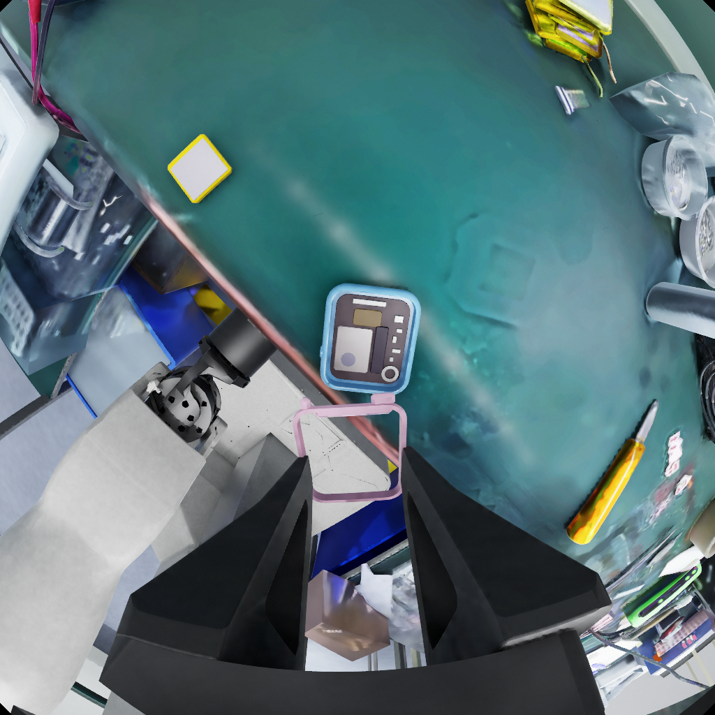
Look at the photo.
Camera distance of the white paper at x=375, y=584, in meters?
0.744 m.
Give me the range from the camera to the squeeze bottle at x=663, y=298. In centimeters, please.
Somewhere near 12.8 cm.
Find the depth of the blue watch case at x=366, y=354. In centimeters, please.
About 14.6 cm.
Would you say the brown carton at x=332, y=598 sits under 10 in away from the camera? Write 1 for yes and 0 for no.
0
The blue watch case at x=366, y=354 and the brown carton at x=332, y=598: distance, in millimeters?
My estimate is 796 mm.
